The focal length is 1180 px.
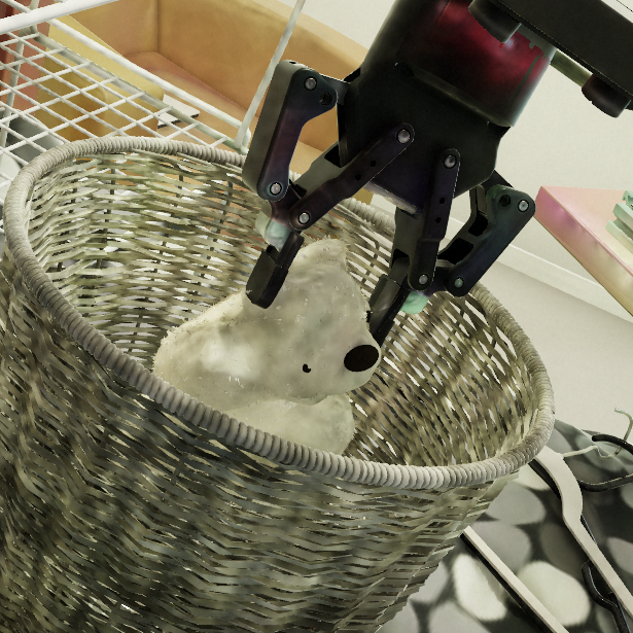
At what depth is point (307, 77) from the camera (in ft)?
1.63

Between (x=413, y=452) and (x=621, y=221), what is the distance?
863 mm

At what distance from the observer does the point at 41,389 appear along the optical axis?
0.48m

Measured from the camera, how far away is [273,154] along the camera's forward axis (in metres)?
0.50

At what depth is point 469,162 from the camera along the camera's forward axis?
54.0cm

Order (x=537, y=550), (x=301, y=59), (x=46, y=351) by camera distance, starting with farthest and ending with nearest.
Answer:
(x=301, y=59), (x=537, y=550), (x=46, y=351)

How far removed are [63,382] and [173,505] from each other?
0.07 m

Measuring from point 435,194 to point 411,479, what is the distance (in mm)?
141

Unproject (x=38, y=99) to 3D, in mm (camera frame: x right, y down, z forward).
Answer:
(-449, -351, 1901)

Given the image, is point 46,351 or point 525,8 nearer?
point 525,8

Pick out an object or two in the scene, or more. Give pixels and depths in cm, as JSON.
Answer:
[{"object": "black hanger", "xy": [589, 565], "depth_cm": 85.7}, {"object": "wicker basket", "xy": [29, 540], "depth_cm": 52.2}, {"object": "white wire shelf rack", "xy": [9, 104], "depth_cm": 103.6}, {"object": "white hanger", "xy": [553, 461], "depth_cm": 94.5}]

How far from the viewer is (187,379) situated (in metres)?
0.53

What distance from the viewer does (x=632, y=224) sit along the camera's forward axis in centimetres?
140.2

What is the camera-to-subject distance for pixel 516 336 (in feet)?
2.02

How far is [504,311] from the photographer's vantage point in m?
0.63

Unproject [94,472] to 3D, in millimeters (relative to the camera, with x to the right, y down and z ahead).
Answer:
(-91, 64, 482)

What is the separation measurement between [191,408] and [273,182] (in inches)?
4.70

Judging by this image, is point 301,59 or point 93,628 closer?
point 93,628
